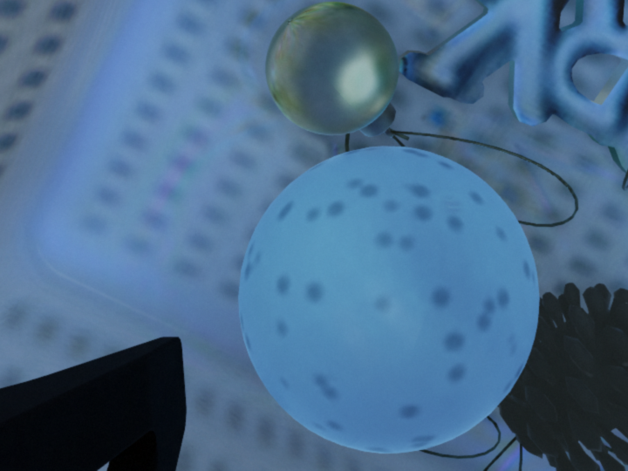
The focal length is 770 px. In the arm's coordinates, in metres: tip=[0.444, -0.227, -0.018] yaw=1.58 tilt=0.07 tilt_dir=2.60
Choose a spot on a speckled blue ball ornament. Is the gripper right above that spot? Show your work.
Speckled blue ball ornament: at (344, 296)
Where the gripper would land: (411, 342)
Gap right in the image ≈ -0.011 m
Gap up in the image ≈ 0.007 m
Image right, in the arm's axes = (cos(yaw), sin(yaw)) = (cos(1.58), sin(1.58)) = (-0.009, 1.000)
Image up, in the arm's axes = (-sin(yaw), cos(yaw)) = (-1.000, -0.009)
Move = gap right * image right + gap up * image up = -0.011 * (-0.009, 1.000) + 0.007 * (-1.000, -0.009) = (-0.007, -0.011) m
Target = tip + move = (0.444, -0.227) + (-0.007, -0.011) = (0.437, -0.238) m
Length of the move = sqrt((-0.007)^2 + (-0.011)^2) = 0.013 m
Lined up (within 0.02 m)? 0.013 < 0.02, so yes
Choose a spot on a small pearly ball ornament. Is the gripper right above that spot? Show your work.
Small pearly ball ornament: at (328, 66)
Where the gripper would land: (411, 342)
Gap right in the image ≈ -0.014 m
Gap up in the image ≈ 0.042 m
Image right, in the arm's axes = (cos(yaw), sin(yaw)) = (cos(1.58), sin(1.58)) = (-0.009, 1.000)
Image up, in the arm's axes = (-sin(yaw), cos(yaw)) = (-1.000, -0.009)
Move = gap right * image right + gap up * image up = -0.014 * (-0.009, 1.000) + 0.042 * (-1.000, -0.009) = (-0.042, -0.014) m
Target = tip + move = (0.444, -0.227) + (-0.042, -0.014) = (0.402, -0.241) m
Length of the move = sqrt((-0.042)^2 + (-0.014)^2) = 0.044 m
Lined up (within 0.02 m)? 0.044 >= 0.02, so no
